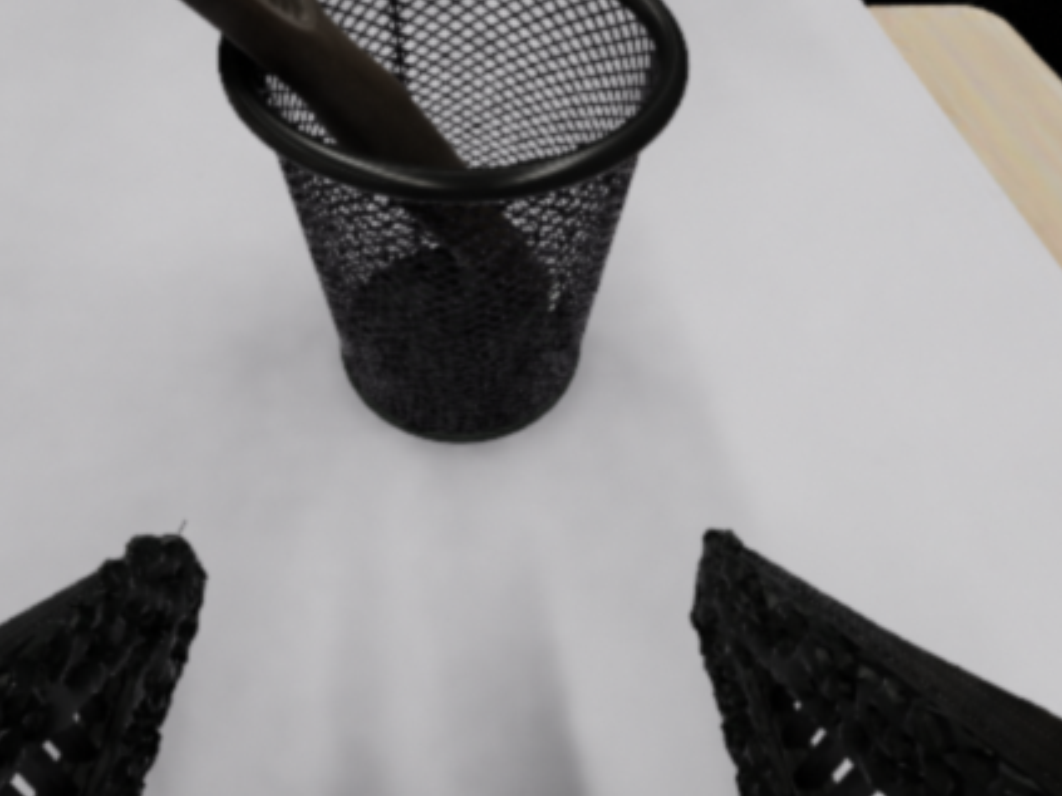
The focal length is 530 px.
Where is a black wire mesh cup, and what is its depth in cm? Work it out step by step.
Position in the image: (664, 89)
Opposite edges: (303, 238), (687, 72)
Apparent span = √((687 − 303)² + (238 − 72)²) = 418 px
True span ≈ 8.2 cm
Distance from the camera = focal length × true span ÷ apparent span = 530 × 8.2 ÷ 418 = 10.4 cm
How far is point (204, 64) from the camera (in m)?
0.259
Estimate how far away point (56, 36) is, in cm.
26.4
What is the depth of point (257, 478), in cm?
16.7
